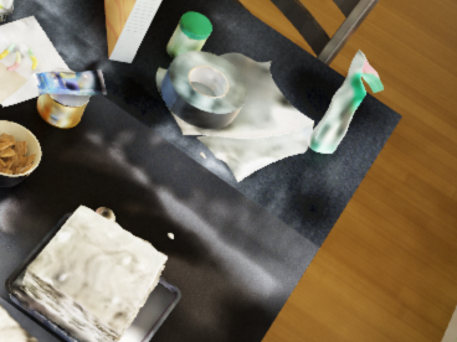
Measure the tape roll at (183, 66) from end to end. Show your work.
True span ≈ 15.2 cm
Edge pixels: (166, 71), (240, 108)
Span in the image = √((240 − 166)² + (108 − 71)²) = 83 px
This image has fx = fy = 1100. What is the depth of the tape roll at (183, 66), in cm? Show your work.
Depth = focal length × true span / span in the image = 1100 × 15.2 / 83 = 201.4 cm
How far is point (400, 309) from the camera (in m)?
2.918
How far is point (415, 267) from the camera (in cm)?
301.8
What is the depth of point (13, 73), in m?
1.962
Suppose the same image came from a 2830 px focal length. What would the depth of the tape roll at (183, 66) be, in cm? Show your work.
Depth = focal length × true span / span in the image = 2830 × 15.2 / 83 = 518.3 cm
